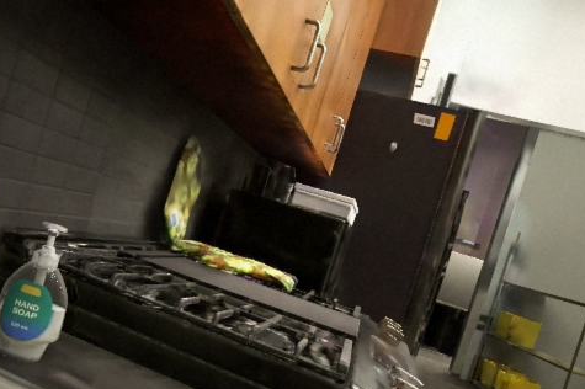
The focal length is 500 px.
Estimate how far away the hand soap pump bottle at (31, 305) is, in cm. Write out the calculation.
Actual size ~ 11.6 cm
Opposite edges: (16, 359), (43, 267)
Size in pixels = sqrt((43 - 16)**2 + (359 - 267)**2) = 96 px
Depth = focal length * actual size / size in pixels = 500 * 11.6 / 96 = 60.4 cm
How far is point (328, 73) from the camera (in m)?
1.365
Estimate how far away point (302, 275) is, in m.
1.452
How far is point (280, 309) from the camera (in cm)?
91.0
